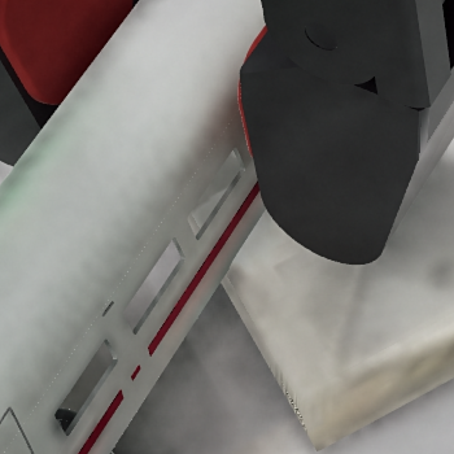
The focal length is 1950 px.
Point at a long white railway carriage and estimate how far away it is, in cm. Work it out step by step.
Position in the image: (56, 239)
Edge pixels: (1, 182), (191, 326)
Size in the image = √((191 − 1)² + (326 − 182)²) = 238 px
Actual size ≈ 4.5 cm
Distance = focal length × actual size / size in the image = 1950 × 4.5 / 238 = 36.9 cm
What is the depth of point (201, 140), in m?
0.356
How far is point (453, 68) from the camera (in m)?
0.319
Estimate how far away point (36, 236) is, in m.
0.342
